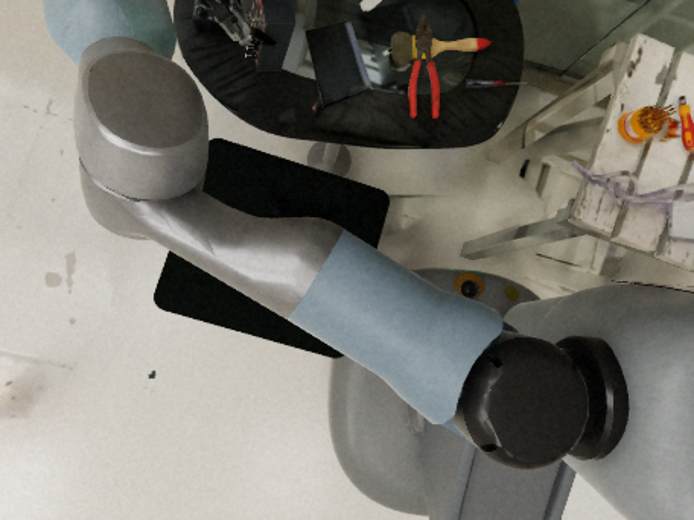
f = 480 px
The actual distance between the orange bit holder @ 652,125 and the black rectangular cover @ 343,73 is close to 52.8 cm.
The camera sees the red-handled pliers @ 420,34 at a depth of 90.1 cm.
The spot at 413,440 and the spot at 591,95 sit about 79.9 cm from each other.
